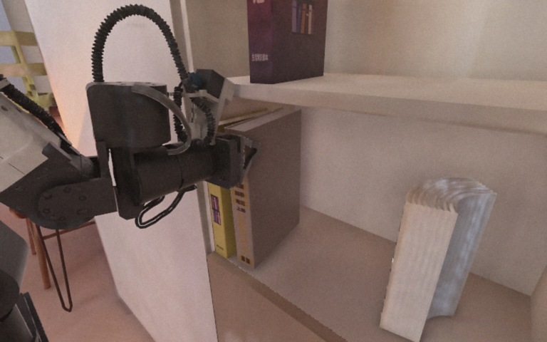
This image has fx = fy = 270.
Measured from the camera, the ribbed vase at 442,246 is 317 mm away.
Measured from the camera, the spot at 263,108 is 570 mm away.
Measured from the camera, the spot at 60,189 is 229 mm away.
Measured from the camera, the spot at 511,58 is 381 mm away.
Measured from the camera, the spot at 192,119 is 339 mm away.
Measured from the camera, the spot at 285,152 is 510 mm away.
